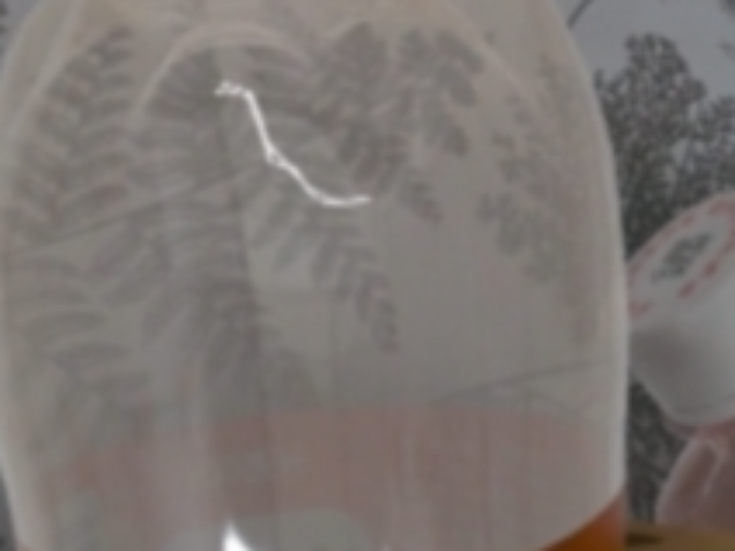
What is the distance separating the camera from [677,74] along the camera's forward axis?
13.4cm

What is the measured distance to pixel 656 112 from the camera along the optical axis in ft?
0.435

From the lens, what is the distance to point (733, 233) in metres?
0.093

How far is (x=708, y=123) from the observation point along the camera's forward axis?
136mm

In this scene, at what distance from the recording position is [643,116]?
0.132 metres

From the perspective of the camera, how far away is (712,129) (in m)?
0.136
